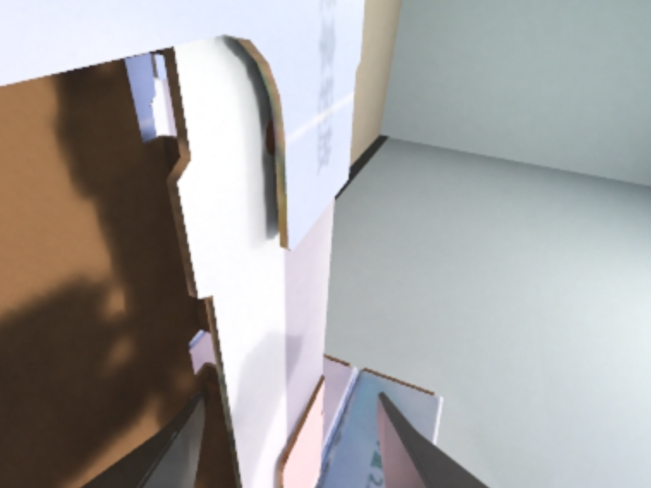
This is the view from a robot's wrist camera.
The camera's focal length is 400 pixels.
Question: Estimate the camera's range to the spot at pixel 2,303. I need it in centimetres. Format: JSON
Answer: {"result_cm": 13.3}

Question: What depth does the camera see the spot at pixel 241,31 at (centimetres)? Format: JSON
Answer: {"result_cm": 7.0}

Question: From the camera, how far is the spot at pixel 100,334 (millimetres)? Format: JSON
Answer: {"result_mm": 181}

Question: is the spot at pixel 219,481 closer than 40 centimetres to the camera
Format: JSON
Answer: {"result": true}

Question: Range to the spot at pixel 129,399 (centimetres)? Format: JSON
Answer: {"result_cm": 21.3}

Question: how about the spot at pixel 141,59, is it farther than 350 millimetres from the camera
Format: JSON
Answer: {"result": false}

